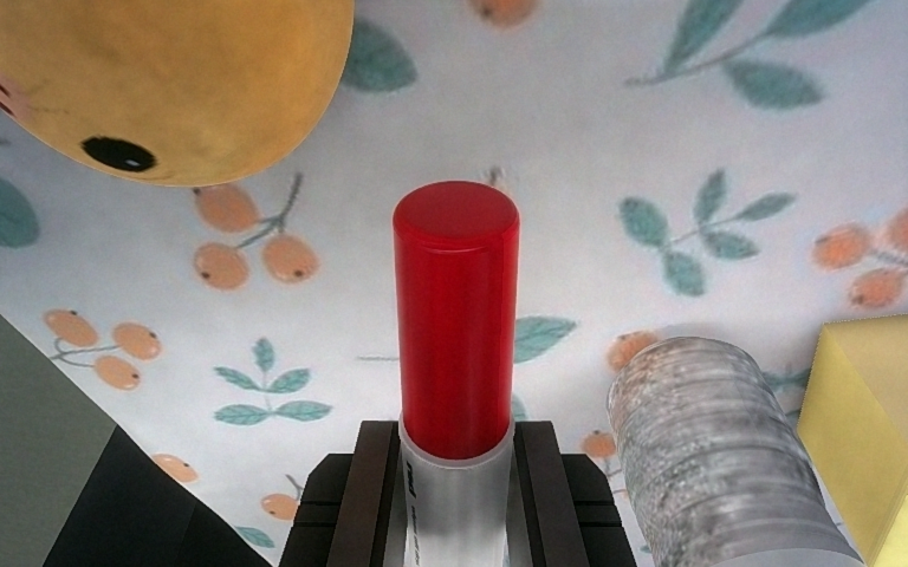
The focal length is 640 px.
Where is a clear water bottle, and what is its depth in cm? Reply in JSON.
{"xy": [715, 507], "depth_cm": 20.2}
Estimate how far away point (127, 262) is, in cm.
24.3
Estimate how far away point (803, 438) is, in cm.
29.7
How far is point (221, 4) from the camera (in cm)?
10.8
